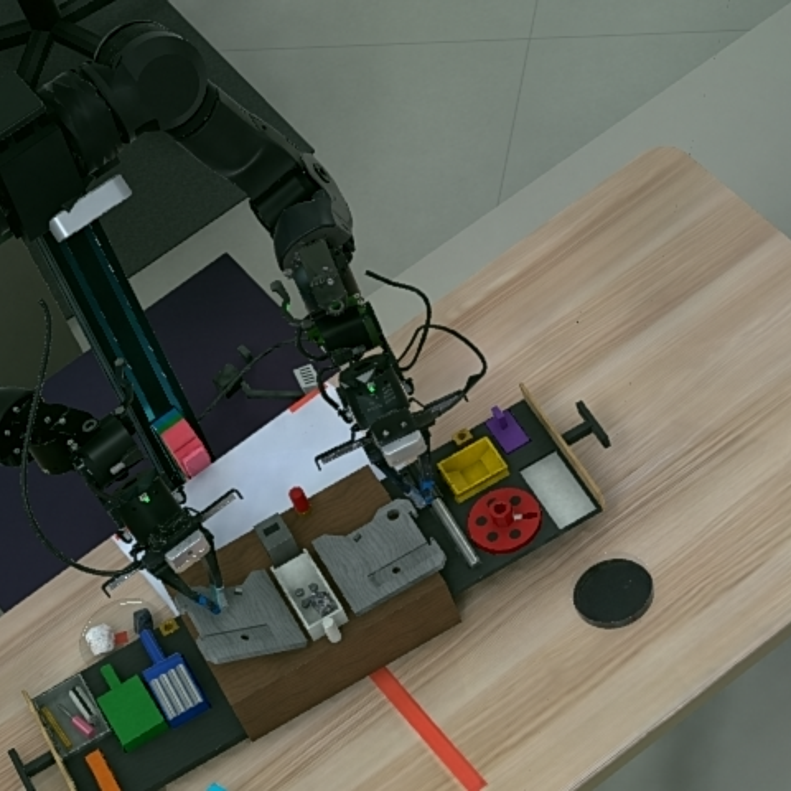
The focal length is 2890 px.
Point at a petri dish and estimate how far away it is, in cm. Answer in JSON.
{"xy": [620, 592], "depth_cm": 296.9}
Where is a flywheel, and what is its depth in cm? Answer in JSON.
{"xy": [506, 529], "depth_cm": 298.7}
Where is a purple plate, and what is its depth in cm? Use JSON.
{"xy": [511, 440], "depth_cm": 305.8}
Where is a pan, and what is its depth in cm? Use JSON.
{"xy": [292, 579], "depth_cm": 297.6}
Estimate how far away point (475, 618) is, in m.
2.997
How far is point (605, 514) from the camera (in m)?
3.033
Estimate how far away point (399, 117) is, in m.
4.477
